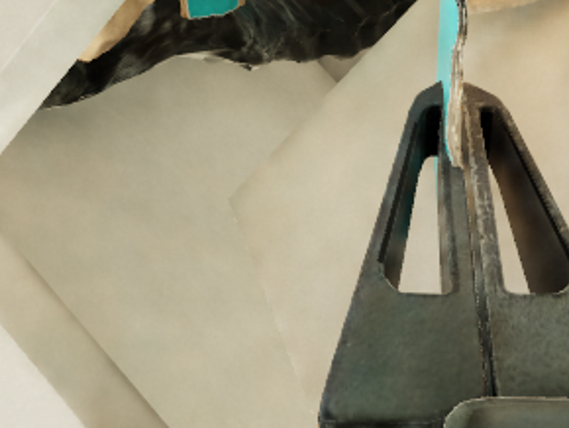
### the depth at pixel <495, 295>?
3.0 inches.

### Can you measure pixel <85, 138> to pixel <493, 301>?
9.8 inches.

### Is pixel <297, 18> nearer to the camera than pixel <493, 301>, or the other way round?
Pixel <493, 301>.

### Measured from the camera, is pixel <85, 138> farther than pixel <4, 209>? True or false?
True.

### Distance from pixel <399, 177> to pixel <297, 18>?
13.1 inches.

